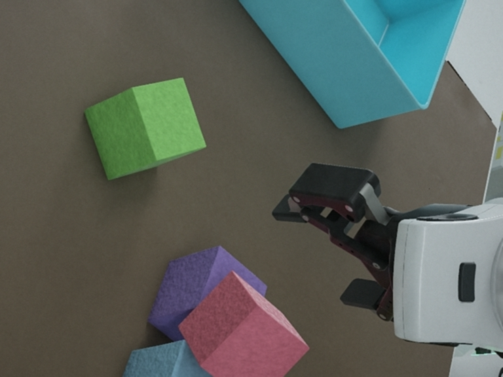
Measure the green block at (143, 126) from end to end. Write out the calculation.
Actual span ≈ 8.6 cm
Opposite edges: (95, 144), (193, 109)
Apparent span = √((193 - 95)² + (144 - 109)²) = 104 px
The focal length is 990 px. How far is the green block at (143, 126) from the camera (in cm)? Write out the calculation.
Distance from the camera = focal length · actual span / apparent span = 990 · 8.6 / 104 = 81.9 cm
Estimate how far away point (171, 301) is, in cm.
80.3
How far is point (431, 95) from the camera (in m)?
1.037
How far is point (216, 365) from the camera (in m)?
0.722
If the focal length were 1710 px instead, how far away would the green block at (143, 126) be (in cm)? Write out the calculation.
Distance from the camera = focal length · actual span / apparent span = 1710 · 8.6 / 104 = 141.4 cm
